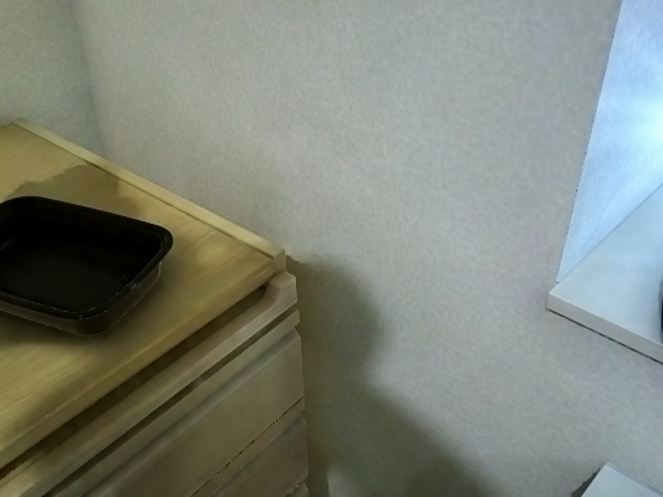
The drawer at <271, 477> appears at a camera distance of 83.0 cm.
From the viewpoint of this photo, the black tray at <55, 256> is 70.0 cm away.
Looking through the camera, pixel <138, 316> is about 62.8 cm away.
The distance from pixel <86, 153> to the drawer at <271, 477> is 48.5 cm.
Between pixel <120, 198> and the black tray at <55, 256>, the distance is 12.8 cm.
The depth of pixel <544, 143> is 54.3 cm.
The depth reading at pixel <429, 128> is 61.6 cm.
